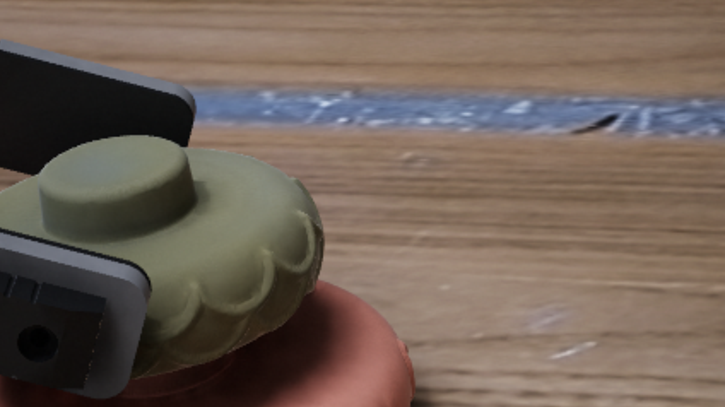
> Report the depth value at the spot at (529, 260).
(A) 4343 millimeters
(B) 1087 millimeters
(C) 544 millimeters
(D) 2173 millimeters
(C) 544 millimeters
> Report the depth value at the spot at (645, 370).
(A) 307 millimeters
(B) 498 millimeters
(B) 498 millimeters
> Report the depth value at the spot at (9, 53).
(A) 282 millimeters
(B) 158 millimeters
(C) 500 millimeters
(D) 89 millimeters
(C) 500 millimeters
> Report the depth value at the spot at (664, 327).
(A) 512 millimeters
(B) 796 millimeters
(A) 512 millimeters
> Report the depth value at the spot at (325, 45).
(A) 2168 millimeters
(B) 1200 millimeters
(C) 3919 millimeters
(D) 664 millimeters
(D) 664 millimeters
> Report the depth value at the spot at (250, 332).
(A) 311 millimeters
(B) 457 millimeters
(B) 457 millimeters
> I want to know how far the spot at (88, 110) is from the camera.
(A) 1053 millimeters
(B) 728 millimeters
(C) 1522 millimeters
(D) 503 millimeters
(D) 503 millimeters
